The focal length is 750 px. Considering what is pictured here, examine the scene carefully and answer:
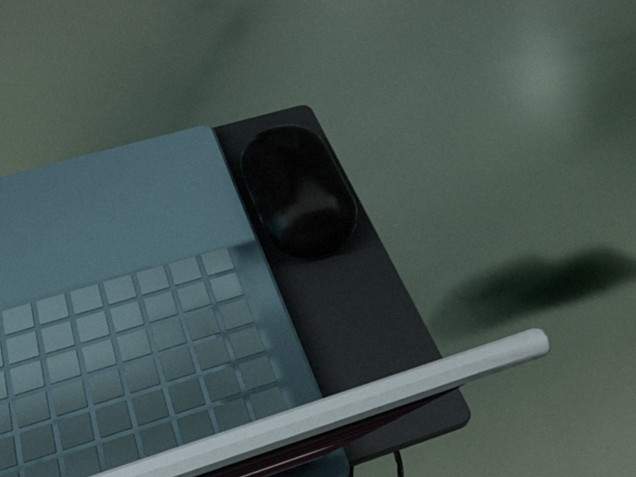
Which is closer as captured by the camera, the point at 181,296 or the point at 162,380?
the point at 162,380

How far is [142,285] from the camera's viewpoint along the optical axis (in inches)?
16.32

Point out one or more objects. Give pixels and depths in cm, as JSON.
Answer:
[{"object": "black mouse", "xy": [271, 168], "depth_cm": 44.1}]

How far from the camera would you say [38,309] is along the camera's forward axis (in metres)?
0.404

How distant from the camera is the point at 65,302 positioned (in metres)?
0.407

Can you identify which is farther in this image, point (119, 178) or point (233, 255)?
point (119, 178)

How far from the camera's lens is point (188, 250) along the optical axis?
0.430 metres

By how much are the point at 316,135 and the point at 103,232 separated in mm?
141

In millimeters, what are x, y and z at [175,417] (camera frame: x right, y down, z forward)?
(-71, 89, 368)

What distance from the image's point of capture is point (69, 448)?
35.7cm

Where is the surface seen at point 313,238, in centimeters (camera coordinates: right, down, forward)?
(-0.3, 0.0, 42.3)

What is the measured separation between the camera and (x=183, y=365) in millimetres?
385

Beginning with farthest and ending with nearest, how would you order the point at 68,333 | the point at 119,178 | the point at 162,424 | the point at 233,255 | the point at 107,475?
1. the point at 119,178
2. the point at 233,255
3. the point at 68,333
4. the point at 162,424
5. the point at 107,475

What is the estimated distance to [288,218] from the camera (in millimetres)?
423

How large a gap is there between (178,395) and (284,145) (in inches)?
6.25

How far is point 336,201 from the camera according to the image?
1.404ft

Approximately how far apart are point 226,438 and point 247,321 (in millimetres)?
276
